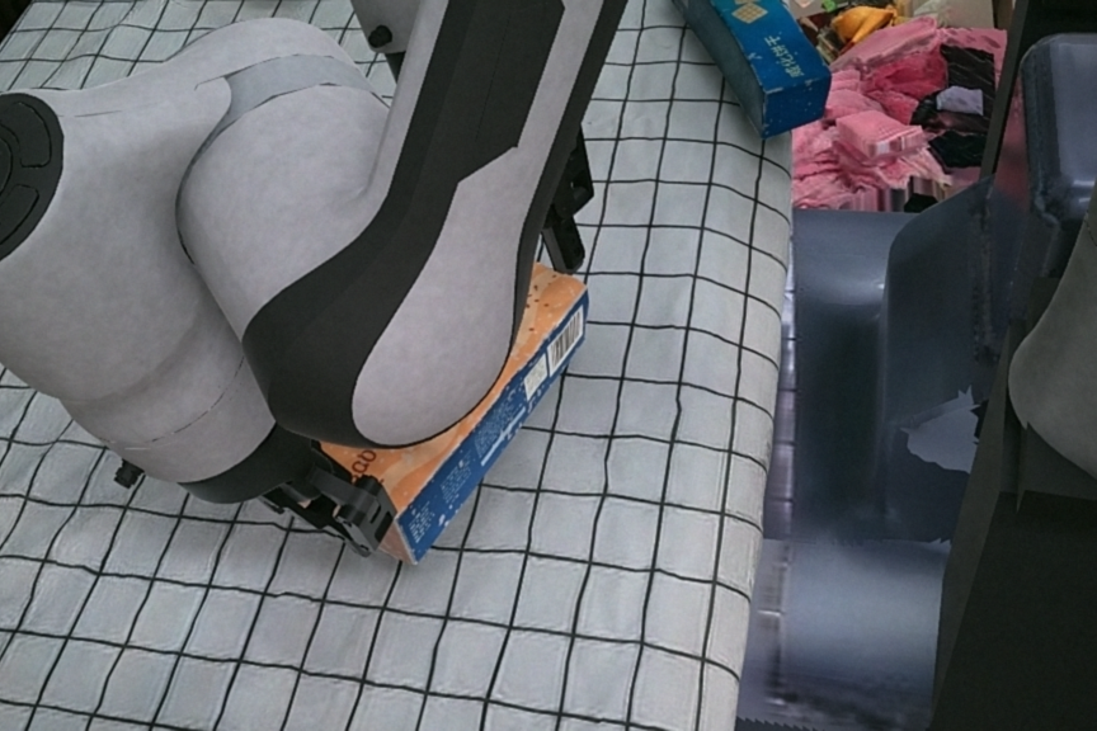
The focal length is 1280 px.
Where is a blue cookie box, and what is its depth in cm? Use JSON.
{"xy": [759, 47], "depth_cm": 98.4}
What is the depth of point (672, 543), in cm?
77.1
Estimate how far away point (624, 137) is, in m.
1.01
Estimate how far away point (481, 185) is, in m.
0.40
